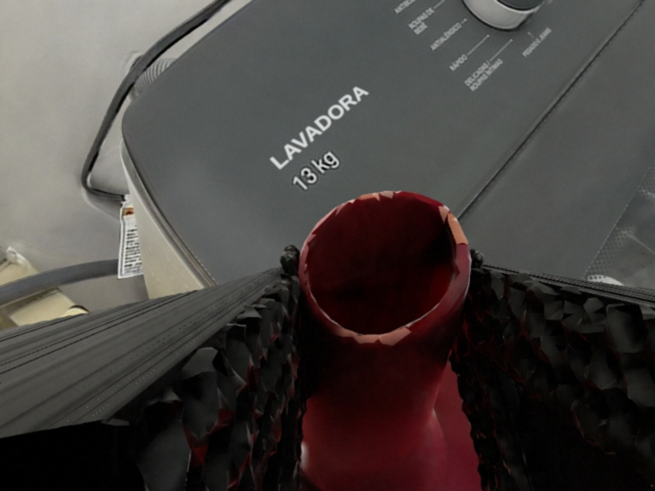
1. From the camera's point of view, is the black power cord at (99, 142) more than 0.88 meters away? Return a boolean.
False
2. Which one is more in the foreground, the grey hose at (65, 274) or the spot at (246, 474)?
The spot at (246, 474).
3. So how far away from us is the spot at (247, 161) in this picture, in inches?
10.4 inches.
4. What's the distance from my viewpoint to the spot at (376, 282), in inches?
3.7 inches.
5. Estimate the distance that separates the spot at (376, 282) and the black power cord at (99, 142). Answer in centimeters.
34.8 centimeters.
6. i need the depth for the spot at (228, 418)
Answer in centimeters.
2.5 centimeters.
